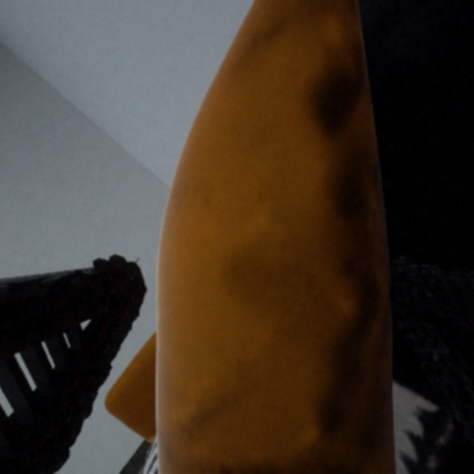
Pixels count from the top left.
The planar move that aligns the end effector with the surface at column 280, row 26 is 0.005m right and 0.082m up.
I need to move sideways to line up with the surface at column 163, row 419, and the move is 0.059m left.
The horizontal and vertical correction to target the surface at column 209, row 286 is 0.025m left and 0.013m down.
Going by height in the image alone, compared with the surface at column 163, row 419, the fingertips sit higher.
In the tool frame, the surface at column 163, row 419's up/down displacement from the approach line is 0.106m down.
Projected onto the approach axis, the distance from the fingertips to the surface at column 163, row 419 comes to 0.013m.
